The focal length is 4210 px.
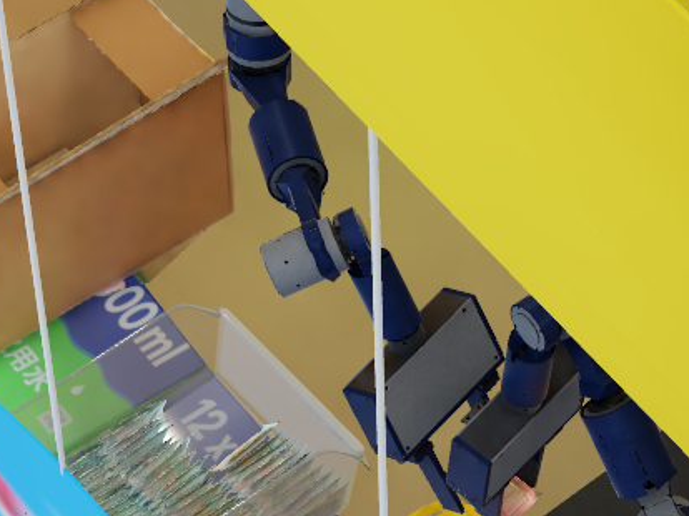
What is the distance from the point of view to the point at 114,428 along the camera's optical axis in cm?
447.3

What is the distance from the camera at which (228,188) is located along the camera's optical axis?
4.654 m

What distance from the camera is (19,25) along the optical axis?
4514 millimetres

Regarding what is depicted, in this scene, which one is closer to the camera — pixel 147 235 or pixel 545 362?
pixel 545 362

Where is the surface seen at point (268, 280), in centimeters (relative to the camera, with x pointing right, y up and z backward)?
(-10.3, -3.1, -575.6)

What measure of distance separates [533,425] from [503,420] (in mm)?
31

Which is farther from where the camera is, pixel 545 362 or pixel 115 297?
pixel 115 297

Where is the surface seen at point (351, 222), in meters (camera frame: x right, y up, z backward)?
(0.007, 0.033, -3.903)

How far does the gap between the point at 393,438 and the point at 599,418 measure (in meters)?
0.236

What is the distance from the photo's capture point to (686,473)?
16.810 ft

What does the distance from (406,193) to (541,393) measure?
1.973m

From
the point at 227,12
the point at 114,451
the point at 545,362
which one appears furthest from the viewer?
the point at 114,451

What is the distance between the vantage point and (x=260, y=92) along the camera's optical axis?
408.7 cm

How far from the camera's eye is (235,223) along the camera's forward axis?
5.815 metres

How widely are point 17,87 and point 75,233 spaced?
0.179m

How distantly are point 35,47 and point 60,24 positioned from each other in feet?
0.121

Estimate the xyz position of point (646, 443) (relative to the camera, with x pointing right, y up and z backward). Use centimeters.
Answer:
(27.5, -16.9, -384.0)

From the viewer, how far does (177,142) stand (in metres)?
4.529

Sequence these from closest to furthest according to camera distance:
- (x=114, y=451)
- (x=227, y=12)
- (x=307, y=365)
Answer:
(x=227, y=12) → (x=114, y=451) → (x=307, y=365)

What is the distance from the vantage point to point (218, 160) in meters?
4.604

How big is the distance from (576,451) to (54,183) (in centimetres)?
134.0

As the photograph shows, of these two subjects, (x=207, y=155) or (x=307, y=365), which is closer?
(x=207, y=155)

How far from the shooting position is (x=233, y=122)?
19.424ft
